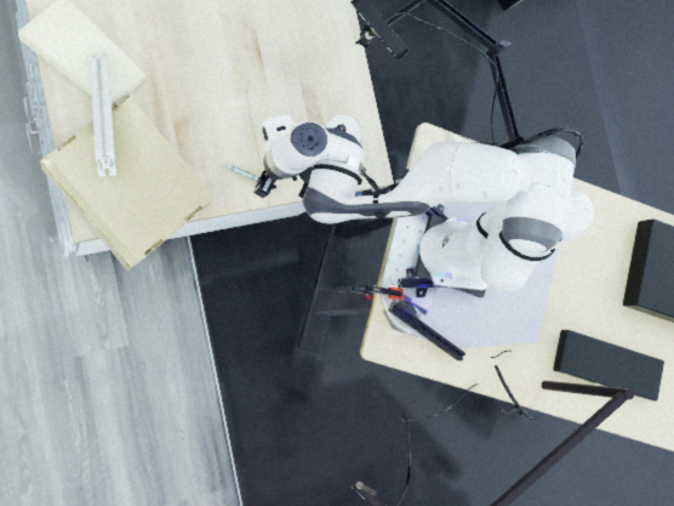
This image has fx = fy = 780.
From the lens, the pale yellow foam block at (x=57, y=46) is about 6 feet away.
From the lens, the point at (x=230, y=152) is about 6 feet away.
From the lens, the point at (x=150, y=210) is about 6 feet away.
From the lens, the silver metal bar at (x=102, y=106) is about 6 feet away.
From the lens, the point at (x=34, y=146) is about 8 feet away.
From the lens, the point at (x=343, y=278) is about 9 feet away.
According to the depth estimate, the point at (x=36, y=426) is 8 feet from the camera.
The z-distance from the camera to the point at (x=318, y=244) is 9 feet.
